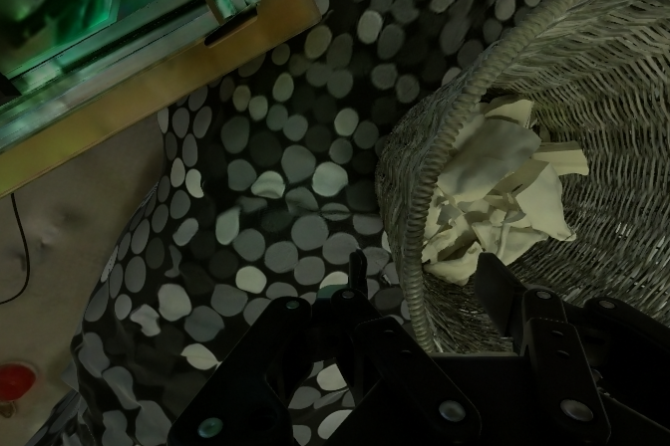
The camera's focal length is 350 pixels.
Do we move right or left to line up with the wicker basket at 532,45?
=> right
Quick check: fingertips to the surface at 423,11, along the approach axis, how far?
=> roughly 285 mm
Is the gap between the fingertips and the surface at 480,39 smaller than 180 mm?
=> no
Shift needed to aim at the surface at 617,68, excluding any forward motion?
=> right: 166 mm, up: 96 mm
